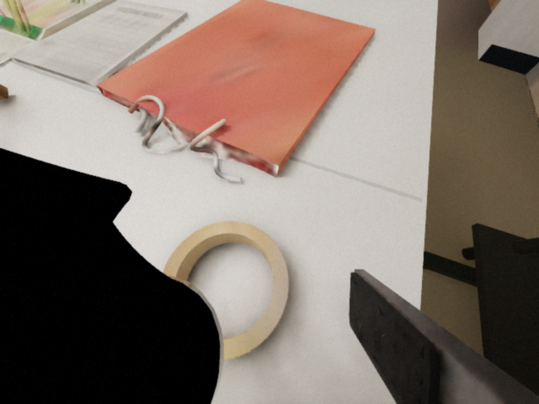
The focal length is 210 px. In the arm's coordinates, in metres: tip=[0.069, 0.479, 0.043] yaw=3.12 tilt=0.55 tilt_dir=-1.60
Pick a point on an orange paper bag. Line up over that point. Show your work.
Orange paper bag: at (278, 79)
Going straight down, the gripper lands at: (257, 305)
Offset right in the image ≈ 0.023 m
Offset up in the image ≈ 0.292 m
Image right, in the arm's axes = (cos(yaw), sin(yaw)) = (cos(3.12), sin(3.12)) = (-1.000, 0.022)
Image up, in the arm's axes = (-sin(yaw), cos(yaw)) = (-0.022, -1.000)
Move = offset right * image right + offset up * image up = 0.023 * (-1.000, 0.022) + 0.292 * (-0.022, -1.000) = (-0.029, -0.291) m
New position = tip + move = (0.069, 0.479) + (-0.029, -0.291) = (0.040, 0.188) m
Distance to move = sqrt((-0.029)^2 + (-0.291)^2) = 0.292 m
Lined up before moving (within 0.02 m)? 0.292 >= 0.02, so no
